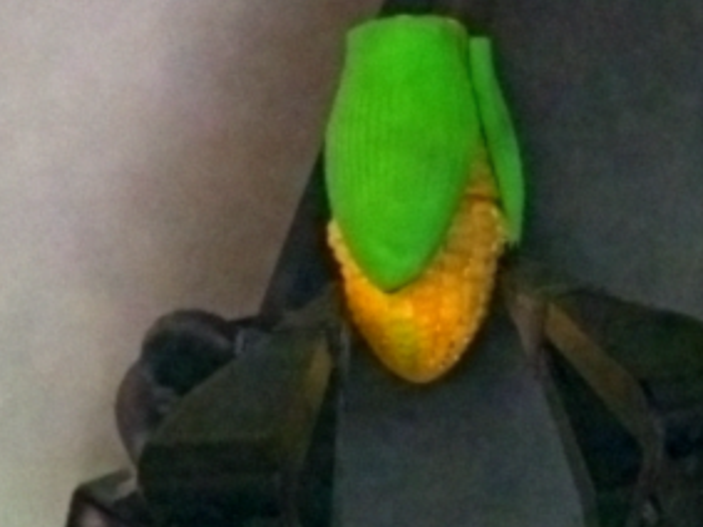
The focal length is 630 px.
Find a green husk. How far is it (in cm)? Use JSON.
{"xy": [426, 137], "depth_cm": 12.2}
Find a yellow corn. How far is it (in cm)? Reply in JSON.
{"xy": [458, 299], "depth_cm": 13.2}
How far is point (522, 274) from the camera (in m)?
0.14
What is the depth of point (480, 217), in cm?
13.0
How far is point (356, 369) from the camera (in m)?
0.17
